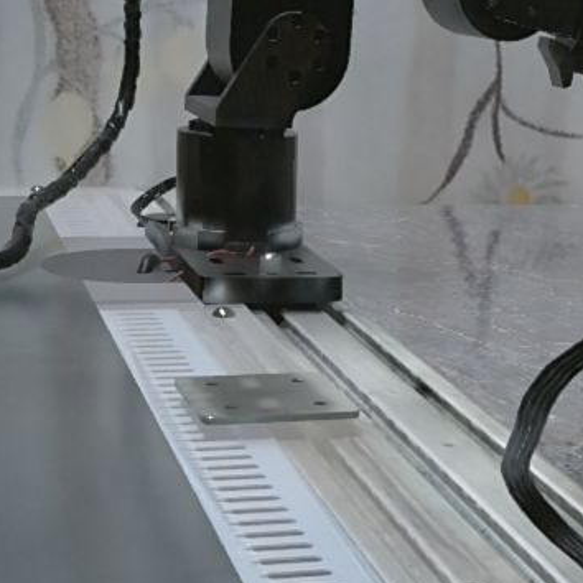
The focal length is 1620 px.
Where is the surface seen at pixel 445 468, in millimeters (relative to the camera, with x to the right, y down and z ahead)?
(52, 60, 547)

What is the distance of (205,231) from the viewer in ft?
2.769

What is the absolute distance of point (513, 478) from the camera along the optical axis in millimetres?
380

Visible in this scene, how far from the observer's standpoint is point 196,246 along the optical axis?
84.8 centimetres

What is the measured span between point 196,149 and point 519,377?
0.243 m

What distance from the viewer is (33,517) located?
1.546ft

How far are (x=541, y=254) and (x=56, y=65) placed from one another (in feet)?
1.258

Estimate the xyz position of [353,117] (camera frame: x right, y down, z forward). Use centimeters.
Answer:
(4.6, -12.9, 121.4)

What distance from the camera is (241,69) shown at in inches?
32.25

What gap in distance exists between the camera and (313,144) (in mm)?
1211

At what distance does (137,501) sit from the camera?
487 millimetres

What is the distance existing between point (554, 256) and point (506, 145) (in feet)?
0.905

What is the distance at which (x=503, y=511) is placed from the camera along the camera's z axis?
1.649 feet

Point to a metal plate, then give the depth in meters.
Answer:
(211, 409), 0.577 meters
